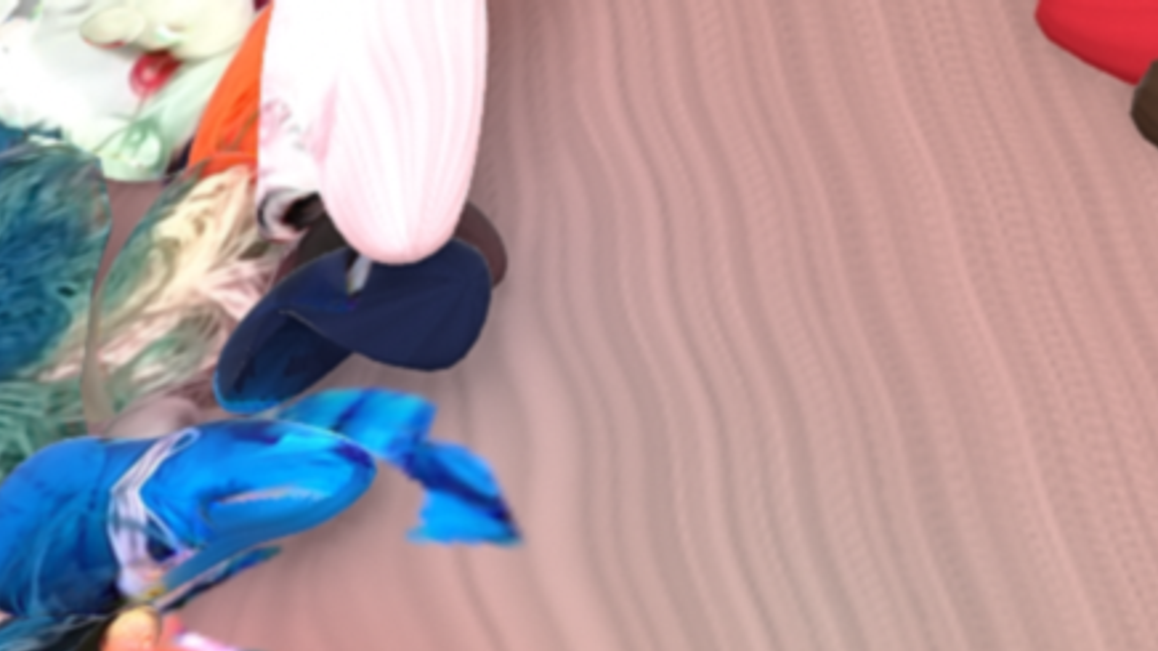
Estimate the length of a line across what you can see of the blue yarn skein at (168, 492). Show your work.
Actual span ≈ 5.5 cm
Edges: (162, 436), (180, 583)
Span in the image = √((180 − 162)² + (583 − 436)²) = 148 px
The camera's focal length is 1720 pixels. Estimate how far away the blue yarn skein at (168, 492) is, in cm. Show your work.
Distance = focal length × actual span ÷ span in the image = 1720 × 5.5 ÷ 148 = 63.9 cm
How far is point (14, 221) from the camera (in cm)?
82.3
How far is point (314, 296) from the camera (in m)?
0.650
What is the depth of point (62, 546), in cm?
62.3
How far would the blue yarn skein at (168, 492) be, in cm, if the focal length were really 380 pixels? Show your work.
Distance = focal length × actual span ÷ span in the image = 380 × 5.5 ÷ 148 = 14.1 cm
